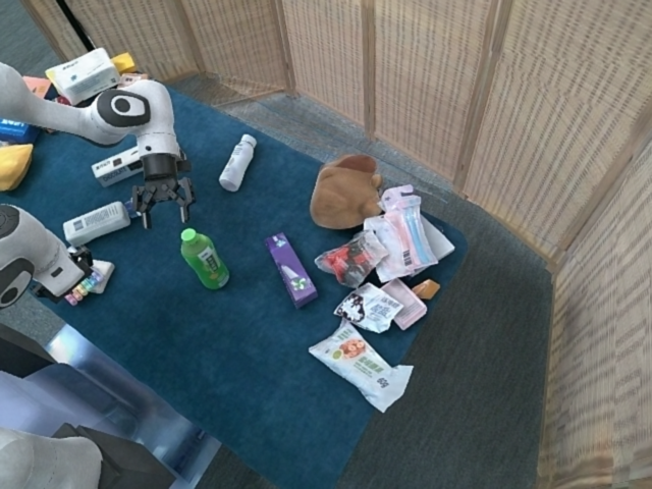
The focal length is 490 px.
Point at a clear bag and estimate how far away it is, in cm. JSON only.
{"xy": [365, 248], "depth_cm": 110.2}
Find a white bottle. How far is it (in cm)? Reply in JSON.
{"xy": [107, 224], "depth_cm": 125.9}
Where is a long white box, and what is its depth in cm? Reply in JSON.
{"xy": [109, 176], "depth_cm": 134.9}
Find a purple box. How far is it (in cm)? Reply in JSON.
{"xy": [283, 251], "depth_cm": 118.2}
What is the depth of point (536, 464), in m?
1.619
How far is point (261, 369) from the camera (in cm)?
108.3
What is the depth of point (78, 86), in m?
1.472
